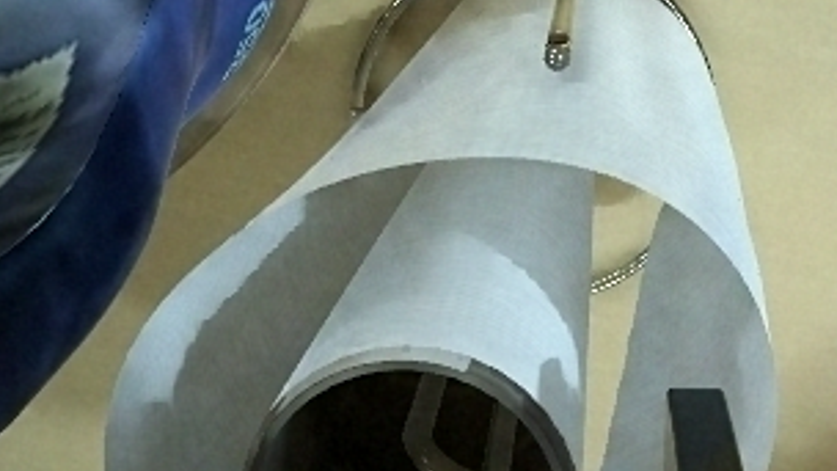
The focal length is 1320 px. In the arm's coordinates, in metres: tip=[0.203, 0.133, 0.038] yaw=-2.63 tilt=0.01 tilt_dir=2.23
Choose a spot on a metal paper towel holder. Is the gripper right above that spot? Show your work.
Metal paper towel holder: at (563, 12)
Spot straight below the gripper: (766, 360)
Gap right in the image ~ -0.035 m
Gap up in the image ~ 0.045 m
Image right, in the arm's axes = (cos(yaw), sin(yaw)) = (cos(-2.63), sin(-2.63)) = (-0.872, -0.490)
Image up, in the arm's axes = (-sin(yaw), cos(yaw)) = (0.490, -0.872)
Move = gap right * image right + gap up * image up = -0.035 * (-0.872, -0.490) + 0.045 * (0.490, -0.872) = (0.053, -0.022) m
Target = tip + move = (0.203, 0.133) + (0.053, -0.022) = (0.256, 0.111) m
Distance to move = sqrt(0.053**2 + (-0.022)**2) = 0.057 m
Lined up (within 0.02 m)? 0.057 >= 0.02, so no
